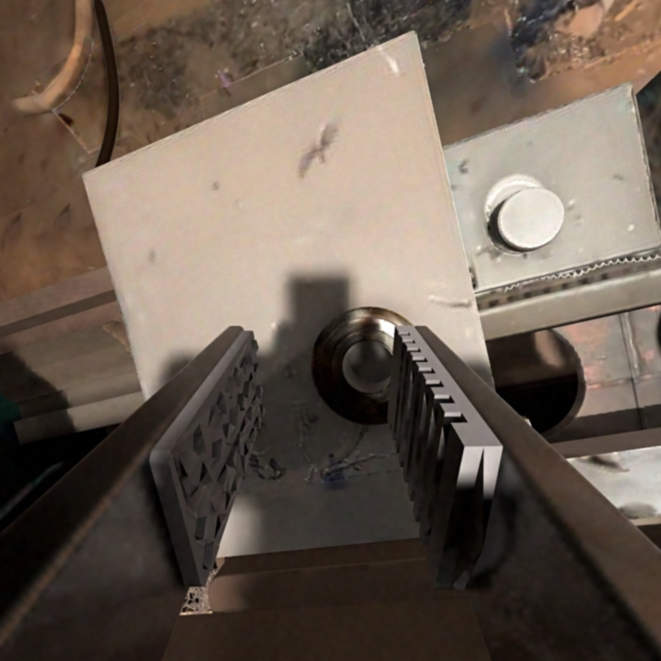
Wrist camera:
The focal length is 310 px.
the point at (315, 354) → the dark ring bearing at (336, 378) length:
1.3 cm
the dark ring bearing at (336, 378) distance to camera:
13.1 cm
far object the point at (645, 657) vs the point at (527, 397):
the point at (527, 397)
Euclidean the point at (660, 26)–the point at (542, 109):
28.7 cm
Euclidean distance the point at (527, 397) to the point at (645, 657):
52.6 cm
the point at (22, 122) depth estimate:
118.7 cm
